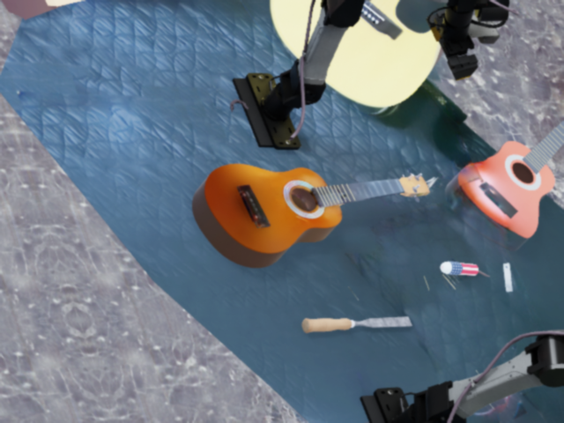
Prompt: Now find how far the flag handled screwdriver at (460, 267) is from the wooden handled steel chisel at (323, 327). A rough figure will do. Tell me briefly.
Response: approx 45 cm

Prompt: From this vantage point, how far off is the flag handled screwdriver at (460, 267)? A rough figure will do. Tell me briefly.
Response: The flag handled screwdriver at (460, 267) sits about 461 cm away.

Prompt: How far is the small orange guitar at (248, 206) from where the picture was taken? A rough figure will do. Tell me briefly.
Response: Its depth is about 432 cm.

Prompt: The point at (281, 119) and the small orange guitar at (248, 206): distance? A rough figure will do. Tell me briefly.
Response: Around 34 cm, point to point.

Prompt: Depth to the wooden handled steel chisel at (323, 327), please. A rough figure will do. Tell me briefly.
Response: Maybe 430 cm.

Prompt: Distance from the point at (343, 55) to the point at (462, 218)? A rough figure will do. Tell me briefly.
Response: Somewhere around 45 cm.

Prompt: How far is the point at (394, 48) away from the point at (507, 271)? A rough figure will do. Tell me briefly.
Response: My estimate is 56 cm.

